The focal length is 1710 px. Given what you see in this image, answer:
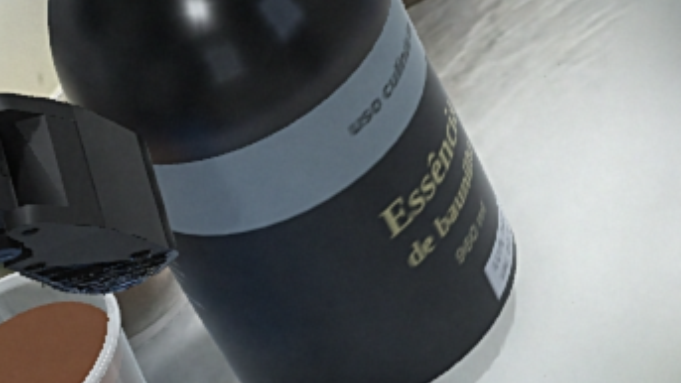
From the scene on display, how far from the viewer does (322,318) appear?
1.528ft

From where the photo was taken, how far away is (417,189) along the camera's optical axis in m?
0.458

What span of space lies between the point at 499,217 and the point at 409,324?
0.049m

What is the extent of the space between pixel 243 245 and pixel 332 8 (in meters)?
0.069

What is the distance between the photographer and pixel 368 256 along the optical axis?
1.498 ft

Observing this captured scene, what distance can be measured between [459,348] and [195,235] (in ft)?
0.285

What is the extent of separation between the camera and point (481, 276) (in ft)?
1.598

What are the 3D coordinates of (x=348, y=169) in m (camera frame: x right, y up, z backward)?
(0.002, 0.006, -0.441)

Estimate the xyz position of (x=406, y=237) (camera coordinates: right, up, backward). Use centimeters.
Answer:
(1.8, -1.2, -46.0)

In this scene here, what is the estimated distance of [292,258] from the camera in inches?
17.77

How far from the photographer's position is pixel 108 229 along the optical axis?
328mm

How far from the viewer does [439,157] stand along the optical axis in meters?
0.465

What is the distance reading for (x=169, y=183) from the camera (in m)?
0.439

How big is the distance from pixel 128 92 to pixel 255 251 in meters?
0.058

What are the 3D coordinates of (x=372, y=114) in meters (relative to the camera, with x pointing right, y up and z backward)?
(0.008, 0.020, -0.440)

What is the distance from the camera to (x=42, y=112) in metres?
0.324
